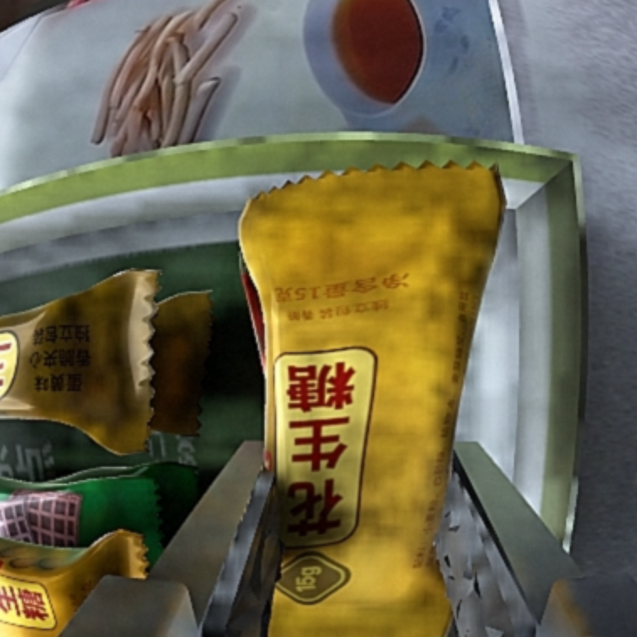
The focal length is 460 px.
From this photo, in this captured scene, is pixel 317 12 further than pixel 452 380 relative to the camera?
Yes

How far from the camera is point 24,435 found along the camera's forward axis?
0.415ft

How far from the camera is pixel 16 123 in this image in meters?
0.14

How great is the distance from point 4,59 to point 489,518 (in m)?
0.22

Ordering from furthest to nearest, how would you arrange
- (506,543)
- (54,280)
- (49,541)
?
1. (54,280)
2. (49,541)
3. (506,543)

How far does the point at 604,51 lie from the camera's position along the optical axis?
0.12 meters

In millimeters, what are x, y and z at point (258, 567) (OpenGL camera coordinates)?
(-6, -24, -41)

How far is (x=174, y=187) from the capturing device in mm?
106

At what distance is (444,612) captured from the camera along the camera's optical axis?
0.07 meters

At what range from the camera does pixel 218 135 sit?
13.0cm

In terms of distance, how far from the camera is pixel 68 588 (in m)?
0.07

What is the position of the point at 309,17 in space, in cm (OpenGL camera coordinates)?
(-0.5, 9.9, -13.1)

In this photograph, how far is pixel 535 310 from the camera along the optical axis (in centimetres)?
10.7

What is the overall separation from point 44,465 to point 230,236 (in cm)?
9.1

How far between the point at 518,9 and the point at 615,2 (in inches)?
1.67

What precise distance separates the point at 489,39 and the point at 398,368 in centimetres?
13.0

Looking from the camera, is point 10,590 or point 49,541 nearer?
point 10,590

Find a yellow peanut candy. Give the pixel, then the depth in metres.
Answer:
[383,321], 0.056 metres
